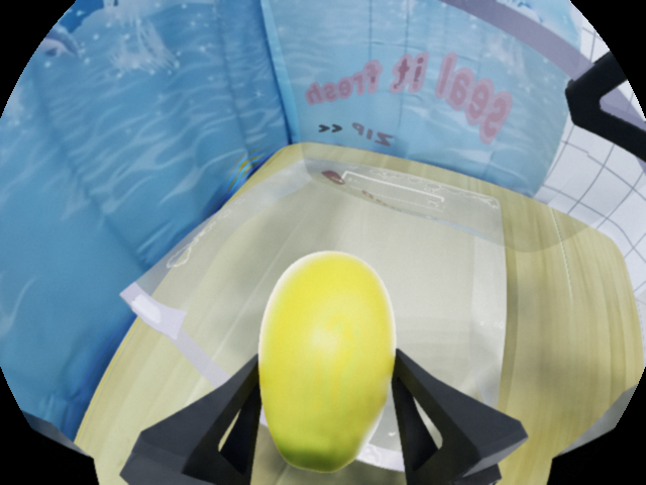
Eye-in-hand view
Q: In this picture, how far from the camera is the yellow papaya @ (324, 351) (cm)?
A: 8.1
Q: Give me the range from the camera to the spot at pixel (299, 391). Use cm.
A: 7.6
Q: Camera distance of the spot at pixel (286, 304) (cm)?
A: 9.5
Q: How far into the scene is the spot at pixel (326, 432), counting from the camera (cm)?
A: 7.0
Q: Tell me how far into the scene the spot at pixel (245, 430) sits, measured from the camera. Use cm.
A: 8.0
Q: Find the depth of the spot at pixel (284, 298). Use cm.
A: 9.8
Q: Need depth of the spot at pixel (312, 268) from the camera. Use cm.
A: 10.4
